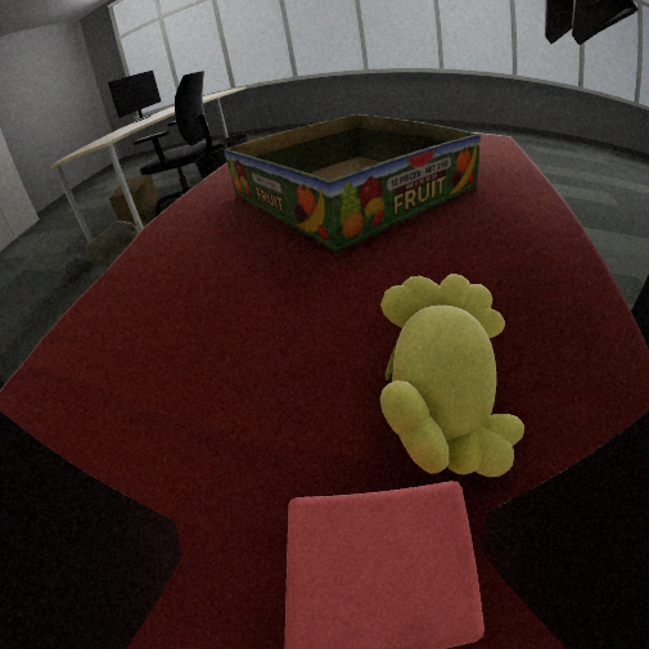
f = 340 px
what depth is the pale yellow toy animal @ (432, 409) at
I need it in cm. The camera sees the pale yellow toy animal @ (432, 409) at a depth of 14.9 cm.
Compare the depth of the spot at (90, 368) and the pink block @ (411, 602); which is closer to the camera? Comparing the spot at (90, 368) and the pink block @ (411, 602), the smaller distance from the camera belongs to the pink block @ (411, 602).
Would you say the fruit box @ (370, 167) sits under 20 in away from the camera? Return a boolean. true
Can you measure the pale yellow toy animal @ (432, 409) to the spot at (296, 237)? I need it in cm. distance from the pale yellow toy animal @ (432, 409) to the spot at (296, 237) is roughly 26.4 cm
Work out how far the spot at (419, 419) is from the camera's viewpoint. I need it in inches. The spot at (419, 419) has a depth from the camera of 5.6 in.
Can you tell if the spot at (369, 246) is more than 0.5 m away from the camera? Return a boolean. false
